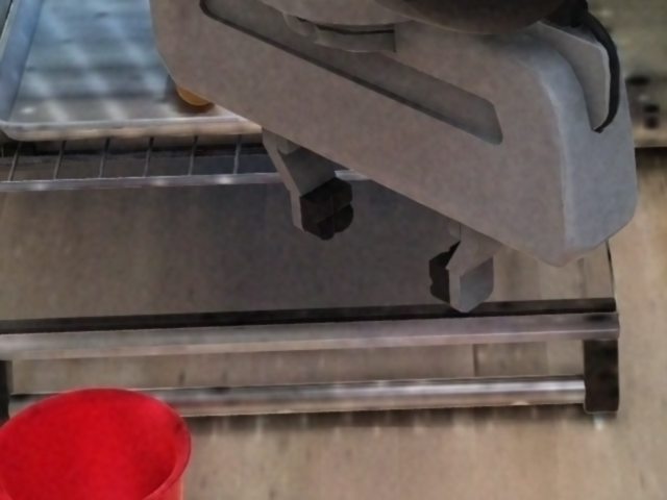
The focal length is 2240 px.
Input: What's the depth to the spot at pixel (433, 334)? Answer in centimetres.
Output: 93.6cm
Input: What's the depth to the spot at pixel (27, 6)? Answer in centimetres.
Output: 103.2cm
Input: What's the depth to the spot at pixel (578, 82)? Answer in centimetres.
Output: 69.2cm
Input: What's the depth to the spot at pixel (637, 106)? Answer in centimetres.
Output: 107.4cm
